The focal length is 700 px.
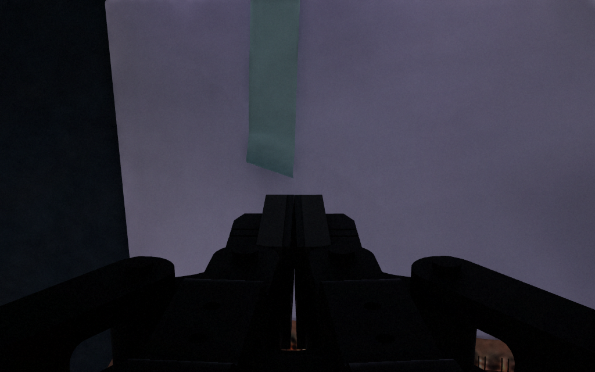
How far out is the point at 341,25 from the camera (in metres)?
0.256

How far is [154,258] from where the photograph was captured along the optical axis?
12.5 cm

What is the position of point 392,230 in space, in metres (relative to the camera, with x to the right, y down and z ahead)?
(0.038, 0.018, 0.276)

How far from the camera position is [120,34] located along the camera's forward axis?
0.274m

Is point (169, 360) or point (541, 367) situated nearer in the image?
point (169, 360)

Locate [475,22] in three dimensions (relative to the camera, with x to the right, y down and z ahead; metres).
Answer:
(0.063, -0.058, 0.246)

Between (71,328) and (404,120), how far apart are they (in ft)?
0.593

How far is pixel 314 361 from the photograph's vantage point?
0.093 metres

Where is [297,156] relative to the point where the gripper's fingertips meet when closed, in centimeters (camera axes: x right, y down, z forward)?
(0.1, -2.5, 10.9)

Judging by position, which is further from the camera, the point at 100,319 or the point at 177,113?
the point at 177,113

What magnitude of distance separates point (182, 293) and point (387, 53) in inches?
6.92

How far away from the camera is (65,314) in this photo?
4.11 inches

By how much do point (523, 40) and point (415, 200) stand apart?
7.1 centimetres

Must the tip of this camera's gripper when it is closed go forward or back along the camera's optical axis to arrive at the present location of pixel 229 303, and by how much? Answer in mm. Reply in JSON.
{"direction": "back", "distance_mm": 68}

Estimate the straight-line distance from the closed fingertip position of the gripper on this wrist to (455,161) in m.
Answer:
0.117

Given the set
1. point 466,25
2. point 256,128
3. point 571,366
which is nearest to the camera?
point 571,366

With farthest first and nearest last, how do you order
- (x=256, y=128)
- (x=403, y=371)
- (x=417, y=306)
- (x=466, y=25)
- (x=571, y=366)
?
(x=256, y=128) → (x=466, y=25) → (x=417, y=306) → (x=571, y=366) → (x=403, y=371)

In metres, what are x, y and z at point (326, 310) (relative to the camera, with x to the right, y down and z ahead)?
(0.004, 0.018, 0.098)

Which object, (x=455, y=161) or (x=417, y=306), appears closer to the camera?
(x=417, y=306)

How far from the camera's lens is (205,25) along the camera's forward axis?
26.6 cm

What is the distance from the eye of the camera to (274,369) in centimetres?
9.2

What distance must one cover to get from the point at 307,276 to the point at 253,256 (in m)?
0.012

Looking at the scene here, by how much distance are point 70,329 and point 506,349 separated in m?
0.217

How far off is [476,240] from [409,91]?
0.064m

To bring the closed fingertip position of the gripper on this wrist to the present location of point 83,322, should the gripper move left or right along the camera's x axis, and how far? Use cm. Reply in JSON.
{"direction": "left", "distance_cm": 3.2}

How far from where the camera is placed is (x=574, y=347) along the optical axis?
0.314ft

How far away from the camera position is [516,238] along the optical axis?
0.267 m
